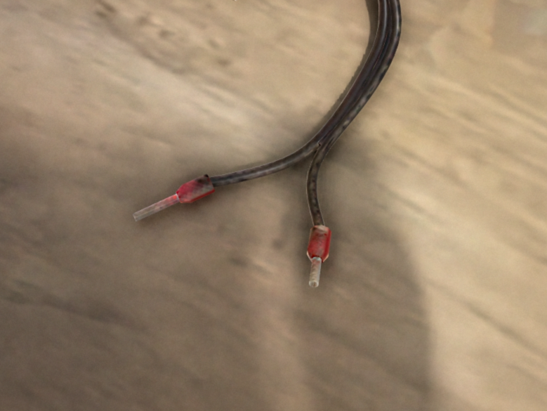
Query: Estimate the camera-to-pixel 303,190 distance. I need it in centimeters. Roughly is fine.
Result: 18 centimetres
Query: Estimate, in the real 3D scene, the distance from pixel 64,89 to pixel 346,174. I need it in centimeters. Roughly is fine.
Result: 6 centimetres
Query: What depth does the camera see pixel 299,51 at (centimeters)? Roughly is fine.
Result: 19 centimetres
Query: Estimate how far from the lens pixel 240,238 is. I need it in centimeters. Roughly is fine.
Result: 18 centimetres
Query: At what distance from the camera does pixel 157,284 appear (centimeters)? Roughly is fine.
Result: 18 centimetres
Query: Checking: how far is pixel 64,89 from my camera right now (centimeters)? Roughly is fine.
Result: 19 centimetres
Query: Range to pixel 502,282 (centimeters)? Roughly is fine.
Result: 18 centimetres
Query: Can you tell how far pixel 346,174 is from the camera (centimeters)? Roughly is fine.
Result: 18 centimetres
